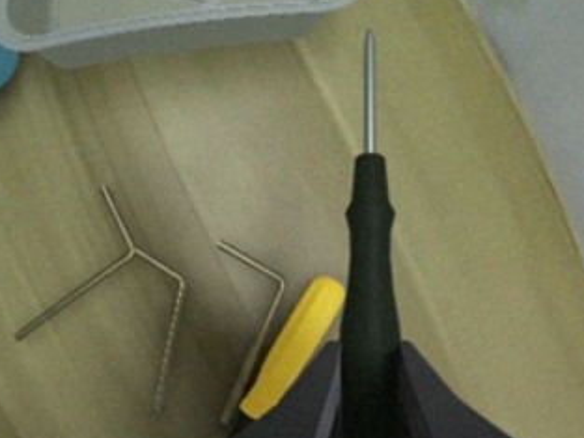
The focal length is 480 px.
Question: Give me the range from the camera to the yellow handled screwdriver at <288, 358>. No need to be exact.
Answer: The camera sees the yellow handled screwdriver at <288, 358> at a depth of 21cm.

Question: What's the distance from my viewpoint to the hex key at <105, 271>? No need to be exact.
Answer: The distance from the camera to the hex key at <105, 271> comes out to 22cm.

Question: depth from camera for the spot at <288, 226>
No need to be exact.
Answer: The camera sees the spot at <288, 226> at a depth of 23cm.

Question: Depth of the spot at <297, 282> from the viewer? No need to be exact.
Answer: From the lens, the spot at <297, 282> is about 23cm away.

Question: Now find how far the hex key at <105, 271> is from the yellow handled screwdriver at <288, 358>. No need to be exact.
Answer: The yellow handled screwdriver at <288, 358> and the hex key at <105, 271> sit about 10cm from each other.

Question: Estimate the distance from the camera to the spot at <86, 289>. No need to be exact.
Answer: The distance from the camera to the spot at <86, 289> comes out to 21cm.

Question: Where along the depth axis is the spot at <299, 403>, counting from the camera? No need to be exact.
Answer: The camera sees the spot at <299, 403> at a depth of 7cm.

